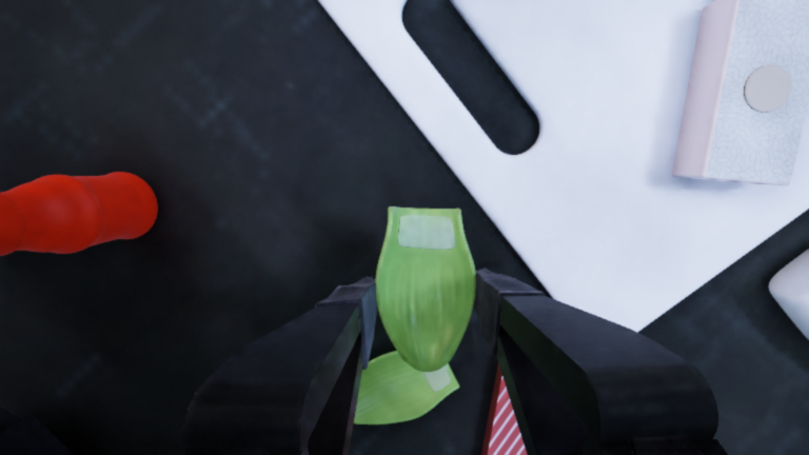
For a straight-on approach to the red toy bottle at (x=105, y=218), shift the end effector twelve centimetres to the left and one centimetre up.
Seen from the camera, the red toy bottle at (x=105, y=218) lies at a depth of sixteen centimetres.
